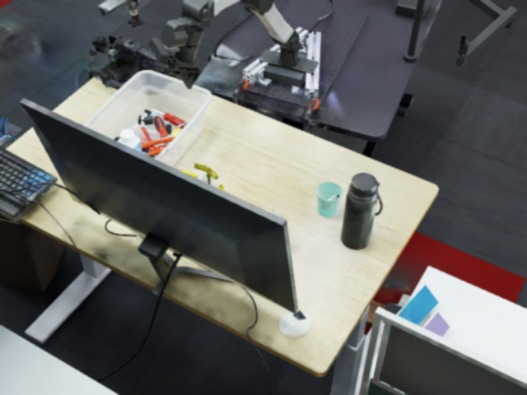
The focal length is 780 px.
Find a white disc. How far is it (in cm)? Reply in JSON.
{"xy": [298, 328], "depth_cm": 197.6}
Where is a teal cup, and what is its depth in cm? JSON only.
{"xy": [326, 189], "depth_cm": 224.5}
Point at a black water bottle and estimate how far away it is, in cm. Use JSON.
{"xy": [352, 221], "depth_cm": 208.2}
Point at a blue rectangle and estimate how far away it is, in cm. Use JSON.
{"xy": [421, 298], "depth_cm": 213.4}
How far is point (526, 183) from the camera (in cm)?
346.3
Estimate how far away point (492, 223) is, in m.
3.298
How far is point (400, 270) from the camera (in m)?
3.116
